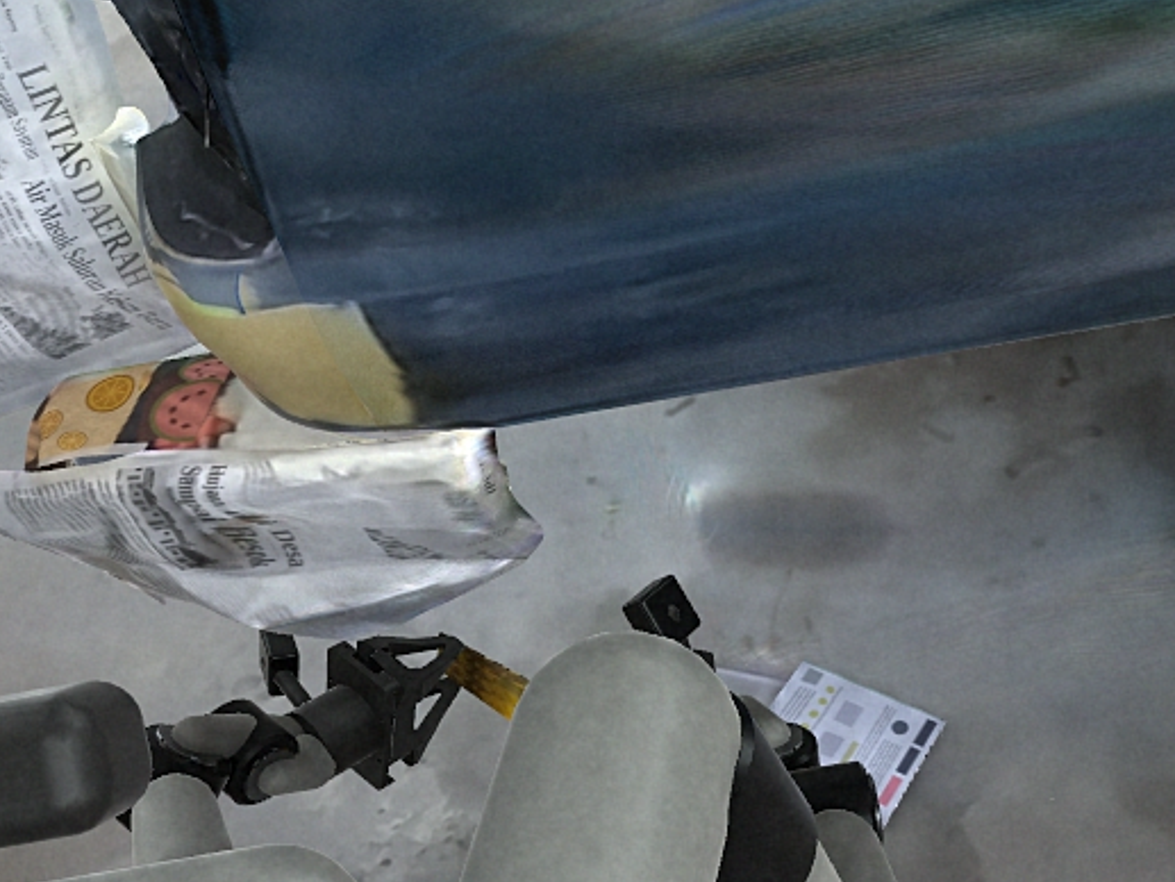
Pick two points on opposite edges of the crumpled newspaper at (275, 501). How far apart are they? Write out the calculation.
Real size ≈ 27.6 cm
Edge pixels: (27, 436), (517, 565)
Size in the image = √((517 - 27)² + (565 - 436)²) = 507 px
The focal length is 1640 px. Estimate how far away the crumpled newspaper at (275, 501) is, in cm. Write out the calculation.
Distance from the camera = focal length · real size / size in the image = 1640 · 27.6 / 507 = 89.3 cm
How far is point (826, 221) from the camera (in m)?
0.733
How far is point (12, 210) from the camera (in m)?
0.833
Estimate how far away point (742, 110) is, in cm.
68.7
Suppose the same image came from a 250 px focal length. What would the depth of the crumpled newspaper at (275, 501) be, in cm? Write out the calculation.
Distance from the camera = focal length · real size / size in the image = 250 · 27.6 / 507 = 13.6 cm
